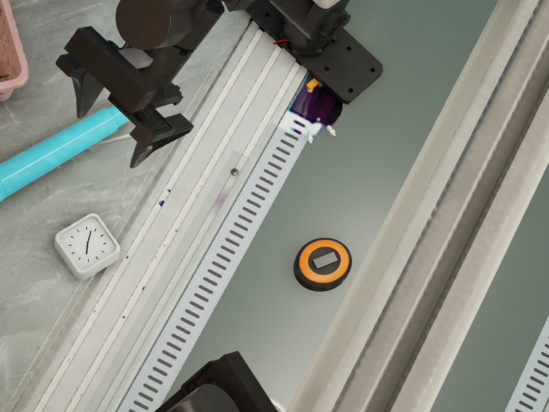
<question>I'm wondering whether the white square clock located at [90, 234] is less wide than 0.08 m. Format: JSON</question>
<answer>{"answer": true}</answer>
